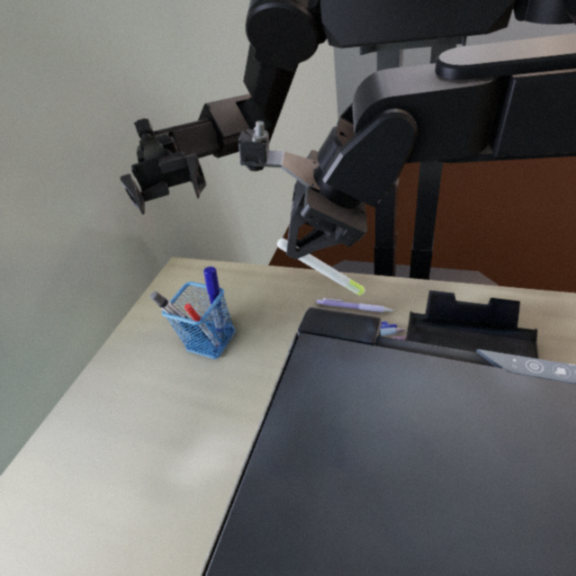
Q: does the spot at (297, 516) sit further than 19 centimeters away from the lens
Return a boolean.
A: True
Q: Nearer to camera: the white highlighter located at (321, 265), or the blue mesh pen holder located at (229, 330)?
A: Looks like the white highlighter.
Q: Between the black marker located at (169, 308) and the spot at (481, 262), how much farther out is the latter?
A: The spot at (481, 262) is farther by 115.7 centimeters.
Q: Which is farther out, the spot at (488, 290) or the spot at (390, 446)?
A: Looks like the spot at (488, 290).
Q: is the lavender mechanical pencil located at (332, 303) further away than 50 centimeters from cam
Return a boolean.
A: True
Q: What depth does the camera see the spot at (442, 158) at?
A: Close to 32.2 centimeters.
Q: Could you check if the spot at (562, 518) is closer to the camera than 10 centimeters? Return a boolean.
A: False
